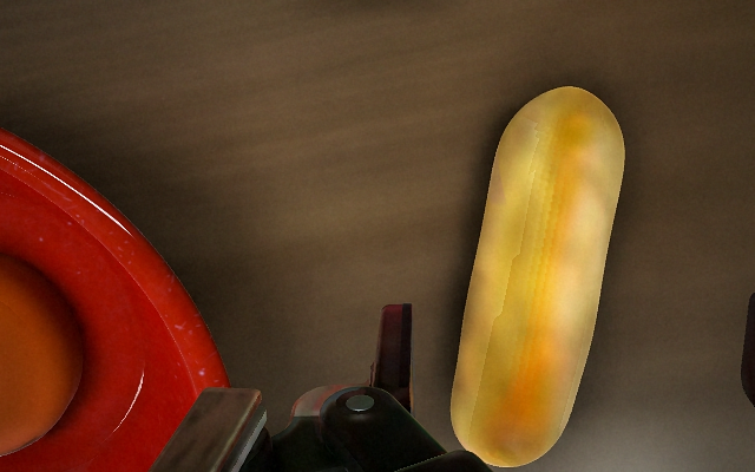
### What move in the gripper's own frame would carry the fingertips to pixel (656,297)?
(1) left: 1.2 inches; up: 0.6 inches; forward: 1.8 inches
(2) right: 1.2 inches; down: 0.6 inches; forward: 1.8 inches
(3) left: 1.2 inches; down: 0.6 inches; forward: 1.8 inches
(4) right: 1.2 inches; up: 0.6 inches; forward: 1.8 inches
2

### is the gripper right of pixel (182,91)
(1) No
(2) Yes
2

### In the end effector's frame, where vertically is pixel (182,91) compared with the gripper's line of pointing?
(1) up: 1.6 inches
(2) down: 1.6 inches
1

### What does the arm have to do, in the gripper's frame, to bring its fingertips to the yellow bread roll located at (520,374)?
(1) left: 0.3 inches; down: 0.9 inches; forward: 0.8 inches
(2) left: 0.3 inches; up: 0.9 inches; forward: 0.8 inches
1

